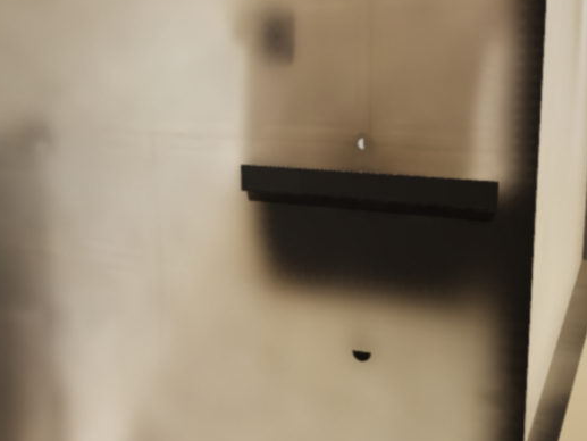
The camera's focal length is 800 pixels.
> camera to point x=317, y=406 distance pls
Answer in m.
Approx. 1.81 m
> How far from the camera would you say point x=452, y=130 is? Answer in m.
Approx. 1.57 m
> In this picture, how far from the camera is point x=99, y=229? Answer in m.
Approx. 1.97 m
